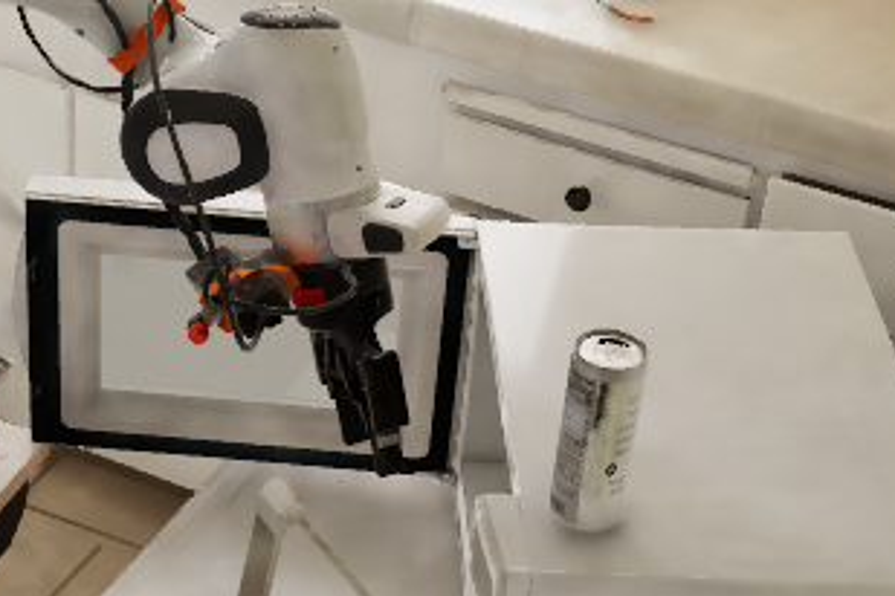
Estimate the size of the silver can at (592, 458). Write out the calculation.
True span ≈ 16.0 cm
Endpoints: (581, 532), (614, 330)
Span in the image = √((614 − 581)² + (532 − 330)²) = 205 px
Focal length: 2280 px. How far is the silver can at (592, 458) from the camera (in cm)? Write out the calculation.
Depth = focal length × true span ÷ span in the image = 2280 × 16.0 ÷ 205 = 178.0 cm
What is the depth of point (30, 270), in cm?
213.7
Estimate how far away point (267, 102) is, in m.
1.612
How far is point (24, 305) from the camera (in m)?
2.233
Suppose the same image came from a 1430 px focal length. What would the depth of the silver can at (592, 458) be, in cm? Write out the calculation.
Depth = focal length × true span ÷ span in the image = 1430 × 16.0 ÷ 205 = 111.6 cm
